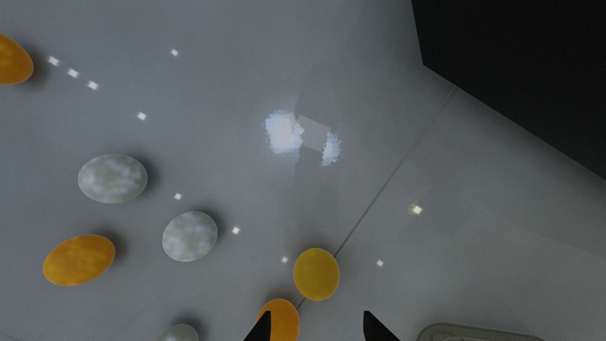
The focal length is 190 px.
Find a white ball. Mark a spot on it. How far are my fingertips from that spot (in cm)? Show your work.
Where the fingertips would meet: at (317, 319), depth ≈ 11.8 cm
White ball: at (123, 176), depth ≈ 14.5 cm
Ahead = object depth - fingertip depth = 14.5 - 11.8 = 2.7 cm
Right of the fingertips ≈ -14.7 cm
Down from the fingertips ≈ -8.9 cm
Distance = sqrt(ahead^2 + right^2 + down^2) = sqrt(2.7^2 + (-14.7)^2 + (-8.9)^2) = 17.4 cm
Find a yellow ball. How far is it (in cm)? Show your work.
Position in the image: (313, 286)
Opposite edges: (293, 274), (339, 274)
Span in pixels = 339 - 293 = 46 px
Real span ≈ 3.8 cm
Distance from the camera = focal length * real span / span in pixels = 190 * 3.8 / 46 = 15.7 cm
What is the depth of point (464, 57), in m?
0.11
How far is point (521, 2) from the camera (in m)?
0.07
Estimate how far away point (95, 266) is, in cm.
15.8
